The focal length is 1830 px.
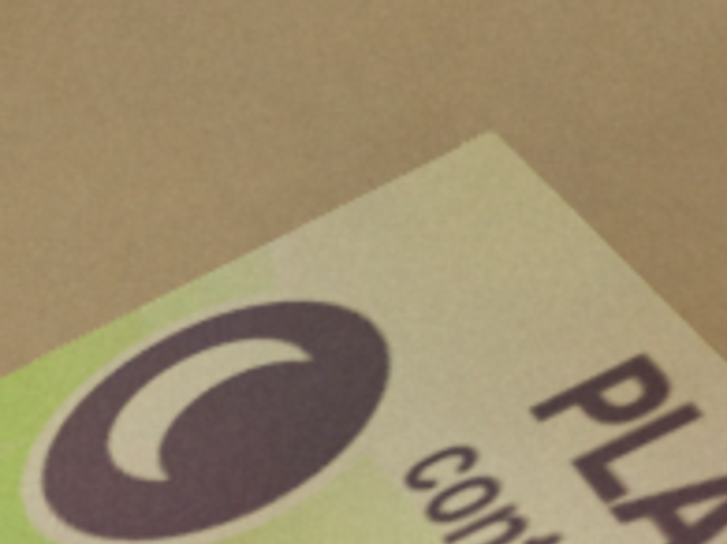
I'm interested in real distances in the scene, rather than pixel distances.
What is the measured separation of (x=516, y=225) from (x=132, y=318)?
0.04m

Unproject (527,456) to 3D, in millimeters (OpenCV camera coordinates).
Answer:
(13, 15, 144)

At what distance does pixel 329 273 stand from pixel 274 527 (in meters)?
0.04

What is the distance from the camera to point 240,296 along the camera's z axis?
0.18 m

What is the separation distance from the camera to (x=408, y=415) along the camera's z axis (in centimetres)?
15.4

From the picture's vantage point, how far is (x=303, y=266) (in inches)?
7.12

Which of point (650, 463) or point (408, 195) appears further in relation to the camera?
point (408, 195)

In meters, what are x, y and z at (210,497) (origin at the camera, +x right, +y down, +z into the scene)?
(-0.013, 0.019, 0.154)

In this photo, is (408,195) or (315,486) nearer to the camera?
(315,486)

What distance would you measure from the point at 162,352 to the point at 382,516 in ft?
0.14

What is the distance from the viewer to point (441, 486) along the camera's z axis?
5.69 inches

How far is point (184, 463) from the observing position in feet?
0.53

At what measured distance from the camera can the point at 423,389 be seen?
156mm

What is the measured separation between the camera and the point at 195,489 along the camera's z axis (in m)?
0.16

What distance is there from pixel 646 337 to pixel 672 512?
0.02 metres

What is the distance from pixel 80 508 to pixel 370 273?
3.6 cm

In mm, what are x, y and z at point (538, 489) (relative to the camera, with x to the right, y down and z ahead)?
(13, 17, 140)

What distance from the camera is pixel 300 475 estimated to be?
0.15 metres

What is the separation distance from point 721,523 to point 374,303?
0.162ft

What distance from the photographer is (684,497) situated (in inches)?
5.28
